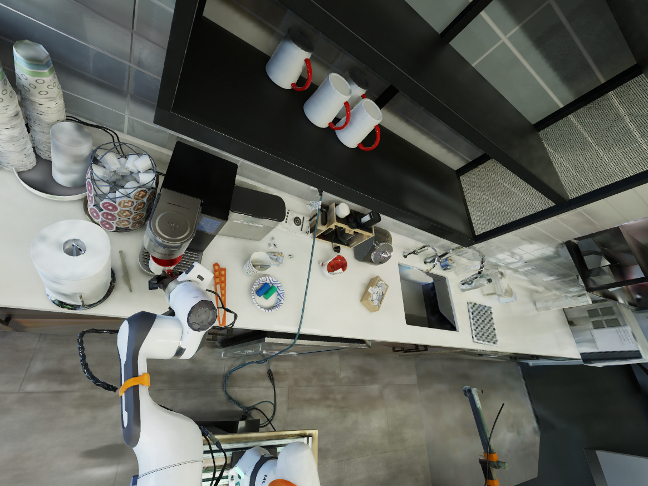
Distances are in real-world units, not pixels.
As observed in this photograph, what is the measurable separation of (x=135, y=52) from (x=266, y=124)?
0.45 meters

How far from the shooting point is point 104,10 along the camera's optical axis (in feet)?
2.16

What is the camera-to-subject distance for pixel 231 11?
668 mm

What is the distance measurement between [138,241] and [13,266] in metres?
0.32

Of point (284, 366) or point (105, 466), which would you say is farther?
point (284, 366)

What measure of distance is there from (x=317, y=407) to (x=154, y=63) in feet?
7.15

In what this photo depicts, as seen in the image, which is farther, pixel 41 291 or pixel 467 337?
pixel 467 337

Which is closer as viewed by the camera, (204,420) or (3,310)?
(3,310)

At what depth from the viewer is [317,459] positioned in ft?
4.01

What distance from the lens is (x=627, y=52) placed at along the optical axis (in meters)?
0.78

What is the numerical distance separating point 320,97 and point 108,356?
1697 millimetres

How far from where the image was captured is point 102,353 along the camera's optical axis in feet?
4.90

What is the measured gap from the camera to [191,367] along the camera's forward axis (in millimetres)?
1710

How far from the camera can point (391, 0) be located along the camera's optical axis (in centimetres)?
59.5

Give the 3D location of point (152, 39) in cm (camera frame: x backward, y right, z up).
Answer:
(-72.0, -45.0, 53.3)

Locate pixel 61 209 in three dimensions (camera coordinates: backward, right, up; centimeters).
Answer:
(-90.5, -86.0, 11.1)

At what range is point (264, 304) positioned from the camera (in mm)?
1199
